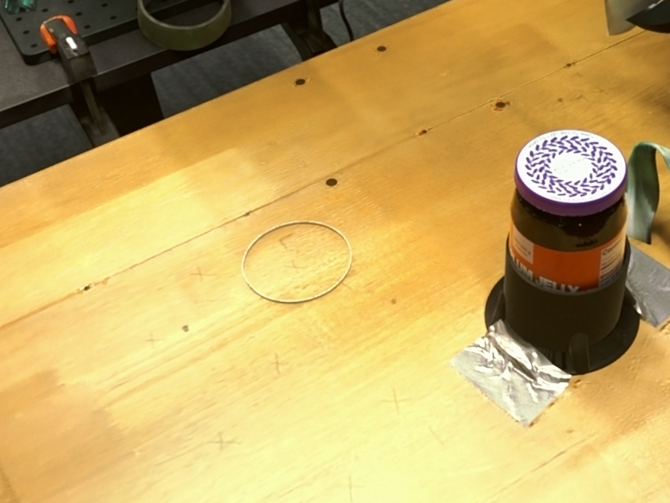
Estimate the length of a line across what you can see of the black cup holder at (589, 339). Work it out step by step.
True size ≈ 10.0 cm
Opposite edges: (485, 302), (633, 305)
Apparent size = √((633 - 485)² + (305 - 302)²) = 148 px
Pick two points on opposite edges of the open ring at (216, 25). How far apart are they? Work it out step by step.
True size ≈ 8.4 cm
Opposite edges: (137, 4), (231, 8)
Apparent size = √((231 - 137)² + (8 - 4)²) = 94 px
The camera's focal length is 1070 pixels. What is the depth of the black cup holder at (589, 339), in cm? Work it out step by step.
Distance = focal length · true size / apparent size = 1070 · 10.0 / 148 = 72.3 cm
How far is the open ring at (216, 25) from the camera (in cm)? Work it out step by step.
Distance = focal length · true size / apparent size = 1070 · 8.4 / 94 = 95.6 cm
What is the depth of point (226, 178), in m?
0.84
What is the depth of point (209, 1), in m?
1.03
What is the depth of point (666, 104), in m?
0.87
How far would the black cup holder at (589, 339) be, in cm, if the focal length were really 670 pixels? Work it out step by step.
Distance = focal length · true size / apparent size = 670 · 10.0 / 148 = 45.3 cm
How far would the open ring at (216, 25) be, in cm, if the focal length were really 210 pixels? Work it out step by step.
Distance = focal length · true size / apparent size = 210 · 8.4 / 94 = 18.8 cm
